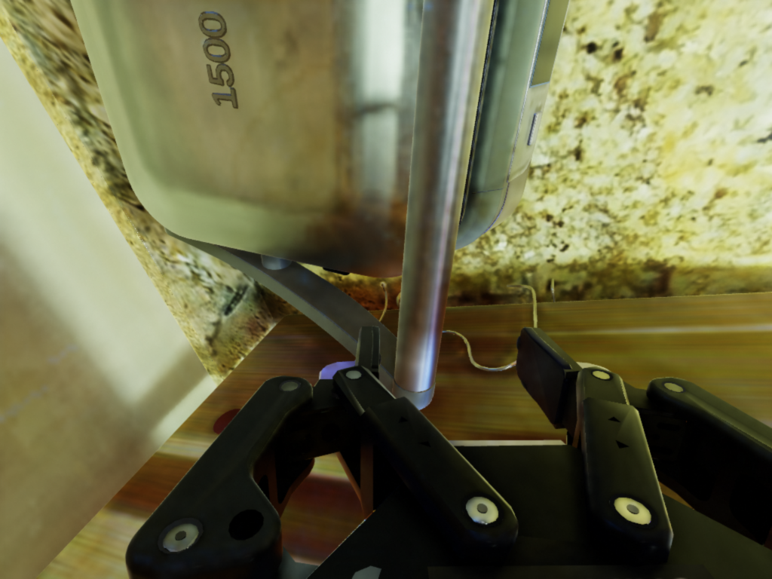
How big is the sideways gap from the hand to point <347, 170>, and which way, in millimetres? Write numbers in words. Answer: Left forty-three millimetres
Point <75, 202> sits on which side of the fingers, left or right? Answer: Left
Looking at the image, is point <35, 447> situated on the gripper's left or right? Answer: Left
In image space from the wrist cam, does the gripper go up or down toward point <35, 447>? Answer: Down
If the hand keeps moving straight where it points, how far until the fingertips are level with point <35, 447>, in millimetres? Write numbers in words. Answer: One hundred two millimetres
